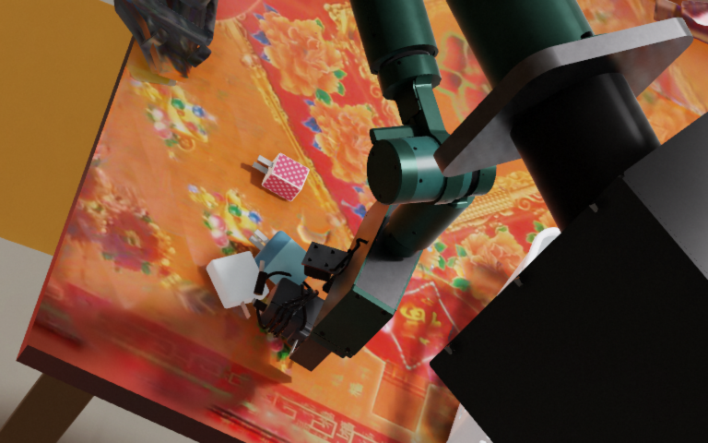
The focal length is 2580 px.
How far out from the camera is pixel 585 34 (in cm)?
176.9

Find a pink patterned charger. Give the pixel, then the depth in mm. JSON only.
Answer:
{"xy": [288, 186], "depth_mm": 2444}

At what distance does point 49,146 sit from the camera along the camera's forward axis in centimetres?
278.8

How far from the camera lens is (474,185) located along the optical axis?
2118mm

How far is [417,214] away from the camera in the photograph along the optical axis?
2.175 m

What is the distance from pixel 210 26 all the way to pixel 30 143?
390 millimetres

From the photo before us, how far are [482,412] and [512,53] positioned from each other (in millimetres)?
267

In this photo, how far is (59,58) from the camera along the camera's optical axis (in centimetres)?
285.1

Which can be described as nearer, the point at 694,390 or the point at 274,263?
the point at 694,390

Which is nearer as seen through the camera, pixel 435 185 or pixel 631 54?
pixel 631 54

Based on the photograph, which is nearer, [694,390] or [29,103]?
[694,390]

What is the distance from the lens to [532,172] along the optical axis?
1.786 meters

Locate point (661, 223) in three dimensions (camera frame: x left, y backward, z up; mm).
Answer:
(-198, -1660, -1)

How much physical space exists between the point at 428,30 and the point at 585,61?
0.421 metres

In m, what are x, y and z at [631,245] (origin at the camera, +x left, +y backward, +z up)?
(-0.181, -1.686, -0.015)

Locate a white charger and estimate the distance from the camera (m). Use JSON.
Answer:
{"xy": [235, 290], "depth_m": 2.364}

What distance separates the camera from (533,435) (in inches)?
72.39

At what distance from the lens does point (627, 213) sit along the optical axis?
167.5 cm

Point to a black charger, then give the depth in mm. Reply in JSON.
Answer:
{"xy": [300, 304], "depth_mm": 2365}

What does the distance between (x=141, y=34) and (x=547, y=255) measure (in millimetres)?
821
